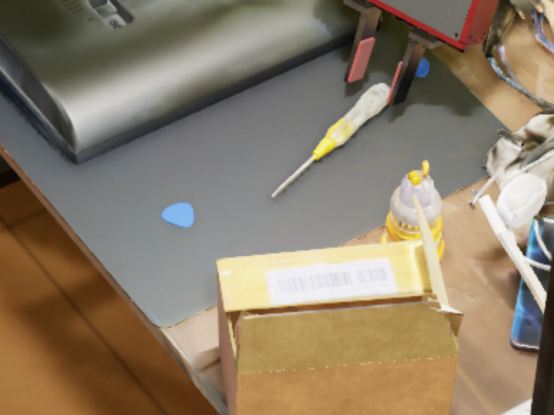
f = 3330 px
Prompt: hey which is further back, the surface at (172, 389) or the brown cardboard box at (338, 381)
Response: surface at (172, 389)

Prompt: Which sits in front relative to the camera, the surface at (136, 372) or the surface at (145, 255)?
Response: surface at (145, 255)

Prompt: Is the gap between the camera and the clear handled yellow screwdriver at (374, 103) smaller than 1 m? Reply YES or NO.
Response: NO

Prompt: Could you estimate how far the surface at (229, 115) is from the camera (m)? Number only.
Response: 3.05

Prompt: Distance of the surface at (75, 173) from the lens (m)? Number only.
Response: 2.99

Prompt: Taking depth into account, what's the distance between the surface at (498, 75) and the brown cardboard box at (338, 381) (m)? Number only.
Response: 0.49

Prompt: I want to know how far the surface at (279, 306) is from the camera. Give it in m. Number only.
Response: 2.73

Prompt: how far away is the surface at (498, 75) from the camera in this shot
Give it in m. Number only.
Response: 3.10

